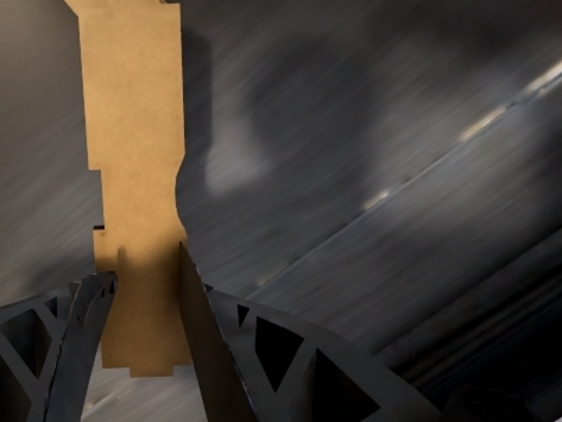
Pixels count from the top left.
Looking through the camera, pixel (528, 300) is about 20.6 cm away.
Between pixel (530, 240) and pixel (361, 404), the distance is 16.2 cm.
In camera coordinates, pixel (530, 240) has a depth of 22.4 cm.
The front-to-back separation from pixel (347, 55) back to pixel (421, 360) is 2.7 cm.
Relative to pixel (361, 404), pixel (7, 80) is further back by 7.0 cm.
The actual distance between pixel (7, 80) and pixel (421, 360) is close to 16.9 cm.
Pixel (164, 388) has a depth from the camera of 20.4 cm.
